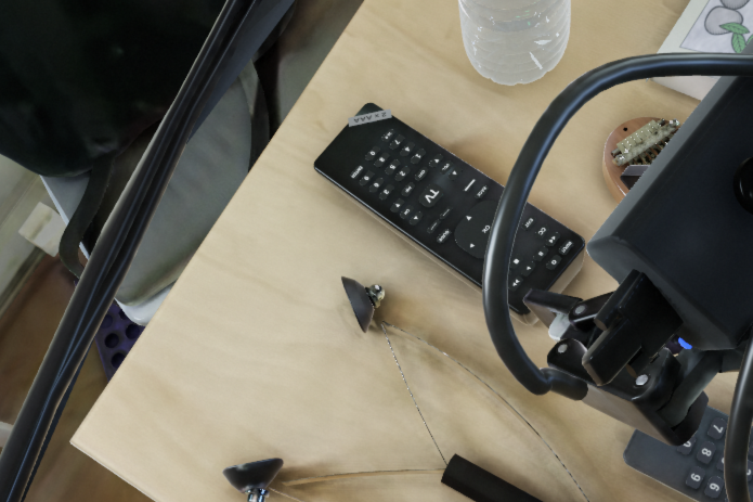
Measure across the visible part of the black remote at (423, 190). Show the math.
Real span ≈ 5.6 cm
Edge pixels: (394, 232), (451, 153)
Apparent span = √((451 - 394)² + (232 - 153)²) = 97 px
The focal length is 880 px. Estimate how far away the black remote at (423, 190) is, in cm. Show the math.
Distance from the camera = focal length × real span / apparent span = 880 × 5.6 / 97 = 50.8 cm
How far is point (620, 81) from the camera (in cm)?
17.9
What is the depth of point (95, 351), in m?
1.386
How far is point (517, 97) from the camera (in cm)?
53.6
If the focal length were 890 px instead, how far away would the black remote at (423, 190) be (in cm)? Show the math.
Distance from the camera = focal length × real span / apparent span = 890 × 5.6 / 97 = 51.4 cm
